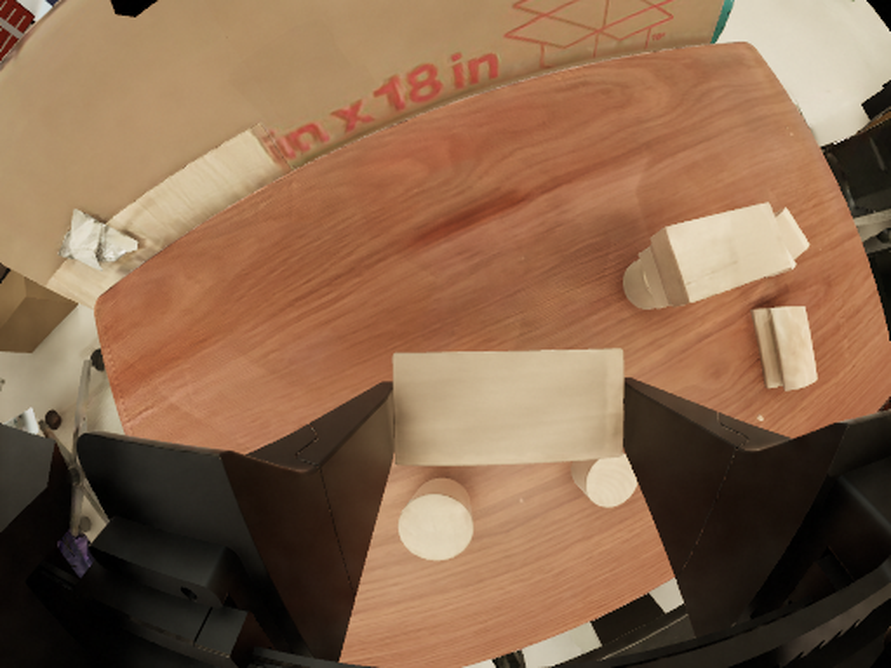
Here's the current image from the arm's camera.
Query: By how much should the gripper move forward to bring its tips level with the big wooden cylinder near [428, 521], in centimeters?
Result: 2.1
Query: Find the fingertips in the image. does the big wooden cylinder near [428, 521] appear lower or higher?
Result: lower
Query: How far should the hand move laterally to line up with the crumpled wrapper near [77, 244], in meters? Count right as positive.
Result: -0.279
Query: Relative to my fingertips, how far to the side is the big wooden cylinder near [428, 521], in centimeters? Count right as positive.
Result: -2.4
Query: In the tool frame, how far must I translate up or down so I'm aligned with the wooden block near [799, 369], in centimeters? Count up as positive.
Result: -2.6
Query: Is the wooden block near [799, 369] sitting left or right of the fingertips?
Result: right
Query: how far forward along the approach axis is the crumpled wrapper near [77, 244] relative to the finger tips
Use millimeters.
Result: 104
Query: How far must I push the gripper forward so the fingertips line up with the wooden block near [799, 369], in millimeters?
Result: 70
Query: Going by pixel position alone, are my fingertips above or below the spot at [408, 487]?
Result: above
